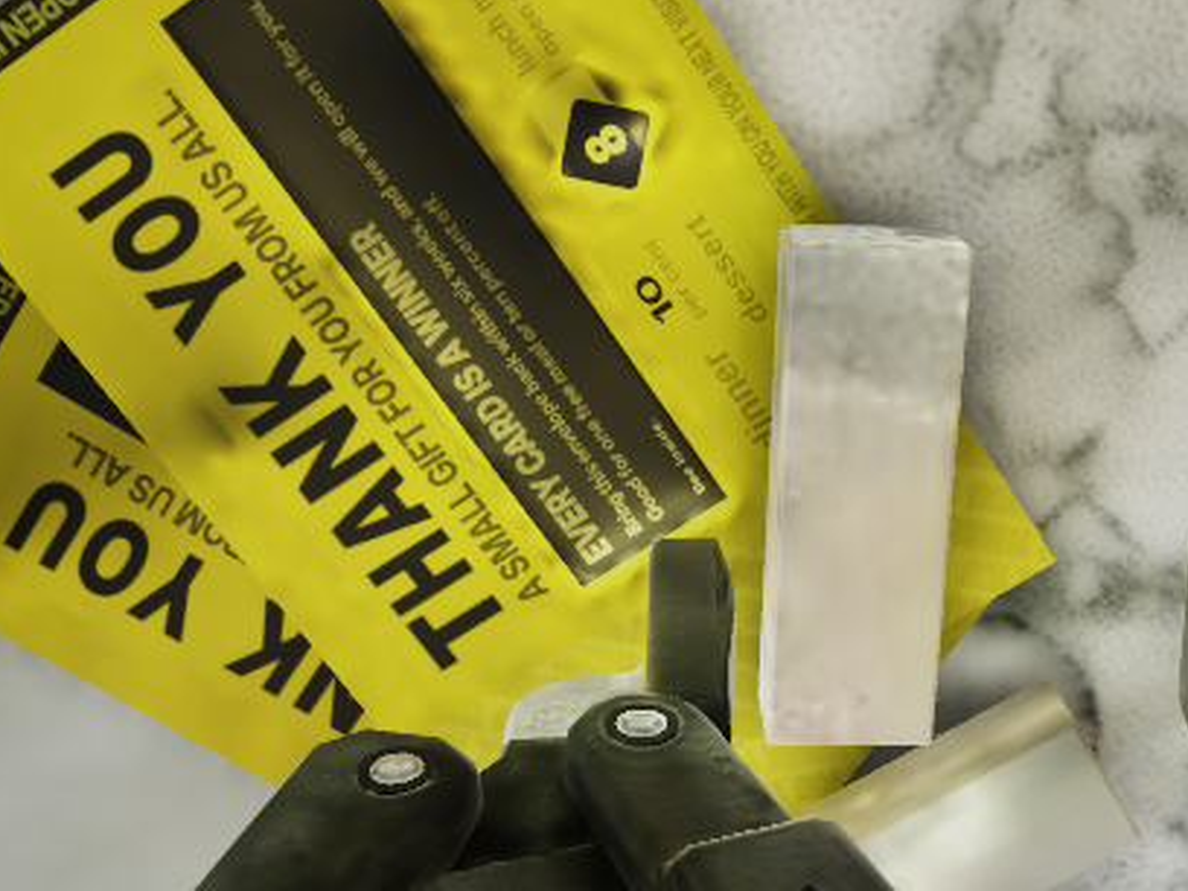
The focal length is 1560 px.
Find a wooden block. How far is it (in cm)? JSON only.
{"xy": [877, 525], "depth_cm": 21.9}
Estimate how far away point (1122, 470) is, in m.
0.238
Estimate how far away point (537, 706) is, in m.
0.134
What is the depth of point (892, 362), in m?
0.213
